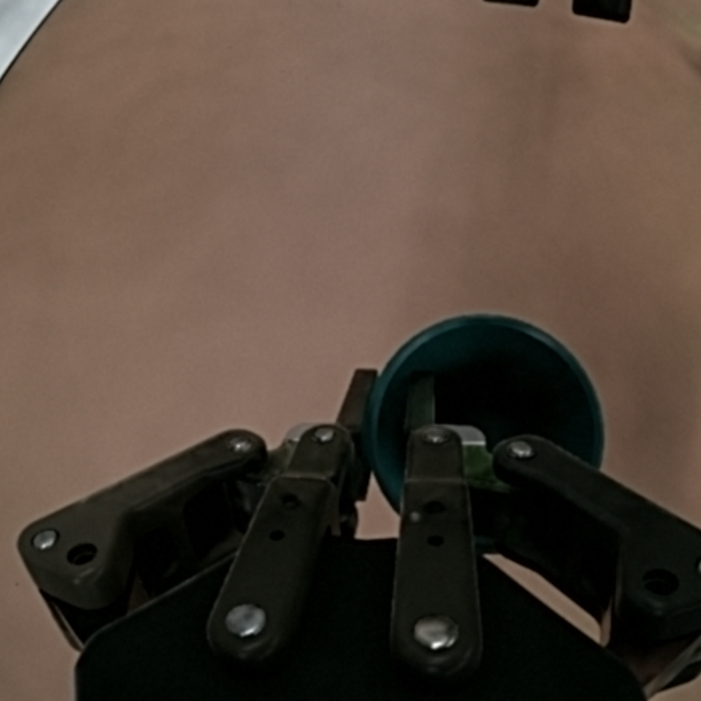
Query: Please give distance of pixel <320, 266> from pixel <447, 399>. [centimeters]
Result: 31.6
Query: distance from pixel <155, 507> to pixel <545, 34>, in centimeters?
Result: 69.0
Query: From the camera, how far is pixel <10, 319>, in centimeters?
Result: 46.6
